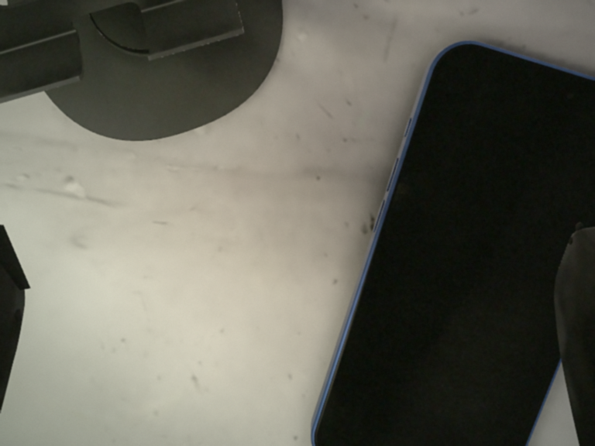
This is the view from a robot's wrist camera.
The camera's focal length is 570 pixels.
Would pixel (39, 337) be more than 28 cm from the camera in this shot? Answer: No
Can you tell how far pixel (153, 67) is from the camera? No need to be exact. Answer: About 18 cm
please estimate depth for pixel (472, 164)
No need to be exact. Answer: About 17 cm
